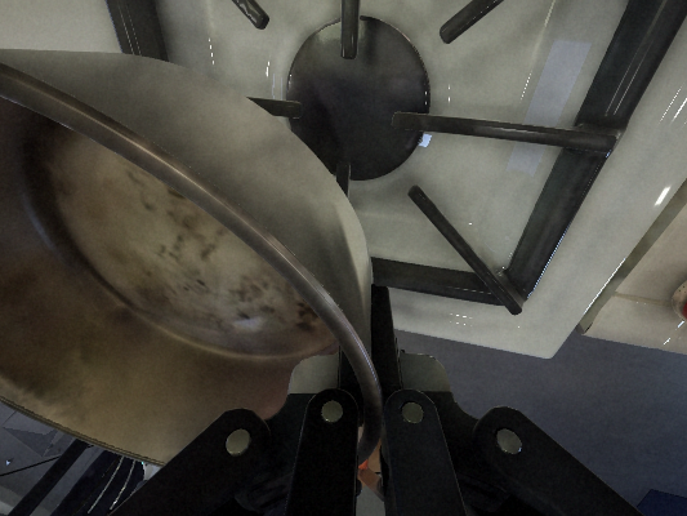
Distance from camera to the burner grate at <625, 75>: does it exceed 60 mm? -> Yes.
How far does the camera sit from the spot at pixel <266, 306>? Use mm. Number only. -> 142
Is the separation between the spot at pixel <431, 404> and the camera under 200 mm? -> Yes.
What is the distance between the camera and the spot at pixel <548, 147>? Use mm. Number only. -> 158
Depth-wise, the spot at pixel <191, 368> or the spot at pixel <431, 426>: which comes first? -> spot at pixel <431, 426>
